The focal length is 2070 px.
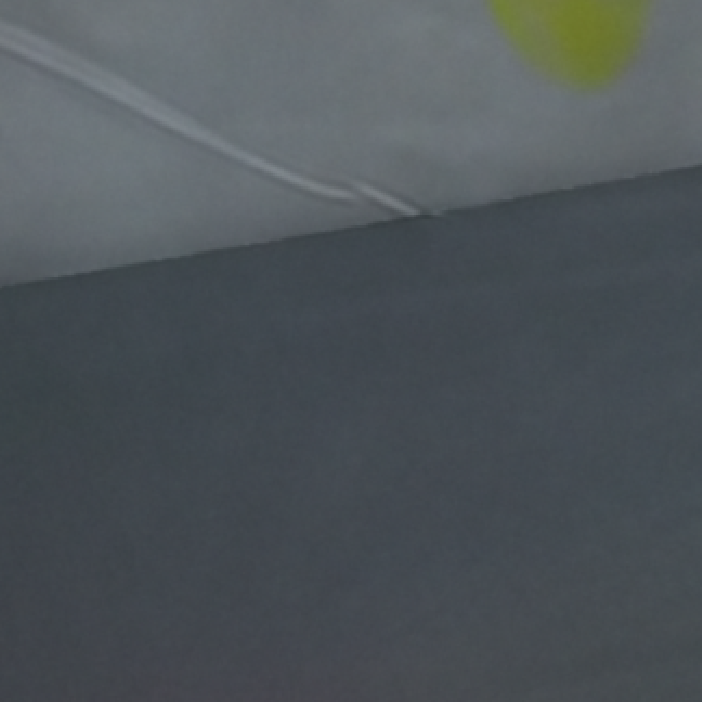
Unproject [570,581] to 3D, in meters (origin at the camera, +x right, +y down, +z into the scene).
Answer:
(0.065, 0.068, 0.607)

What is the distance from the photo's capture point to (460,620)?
23.44 inches

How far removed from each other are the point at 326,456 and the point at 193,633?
0.318 ft

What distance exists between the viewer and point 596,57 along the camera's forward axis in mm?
838

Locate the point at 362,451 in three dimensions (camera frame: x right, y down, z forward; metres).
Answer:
(0.004, 0.033, 0.677)

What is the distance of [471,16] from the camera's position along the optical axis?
817 mm

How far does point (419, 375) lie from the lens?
71.7 centimetres

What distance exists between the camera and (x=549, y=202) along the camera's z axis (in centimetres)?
82.8

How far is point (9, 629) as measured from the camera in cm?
60.9

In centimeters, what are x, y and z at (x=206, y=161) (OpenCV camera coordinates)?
(-5.6, -7.4, 81.1)

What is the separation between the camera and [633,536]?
0.62m

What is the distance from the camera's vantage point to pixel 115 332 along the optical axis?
0.76 m

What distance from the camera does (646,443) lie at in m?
0.67
